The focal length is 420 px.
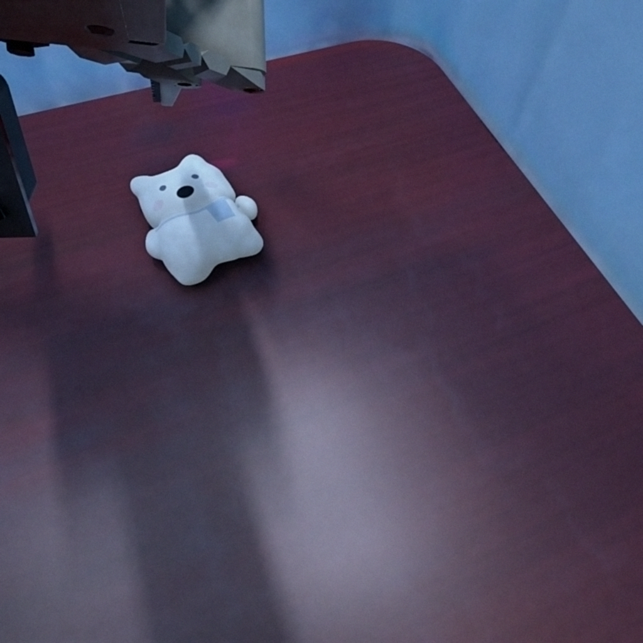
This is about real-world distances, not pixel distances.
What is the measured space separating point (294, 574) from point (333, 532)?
2.2cm

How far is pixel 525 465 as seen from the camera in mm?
189

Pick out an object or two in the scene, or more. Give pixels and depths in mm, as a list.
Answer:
- small white plush bear (192, 230): 207 mm

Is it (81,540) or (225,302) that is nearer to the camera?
(81,540)

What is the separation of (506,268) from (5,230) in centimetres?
22.8

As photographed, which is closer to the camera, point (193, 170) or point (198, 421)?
point (198, 421)

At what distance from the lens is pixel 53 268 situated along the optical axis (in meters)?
0.225

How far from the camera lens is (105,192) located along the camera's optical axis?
249mm

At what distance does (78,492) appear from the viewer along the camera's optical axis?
17.8 cm

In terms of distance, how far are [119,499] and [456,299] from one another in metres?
0.189

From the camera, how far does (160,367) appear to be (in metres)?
0.203

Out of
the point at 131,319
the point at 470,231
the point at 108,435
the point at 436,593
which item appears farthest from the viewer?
the point at 470,231

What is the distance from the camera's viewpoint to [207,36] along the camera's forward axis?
111mm

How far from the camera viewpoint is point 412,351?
8.32 inches

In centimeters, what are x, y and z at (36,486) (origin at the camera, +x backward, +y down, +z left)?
(-17.9, 7.1, 12.3)

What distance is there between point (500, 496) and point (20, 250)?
27.5 cm

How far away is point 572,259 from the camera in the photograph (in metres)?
0.239

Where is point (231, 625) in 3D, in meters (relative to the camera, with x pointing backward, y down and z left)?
(-0.160, 0.117, 0.035)
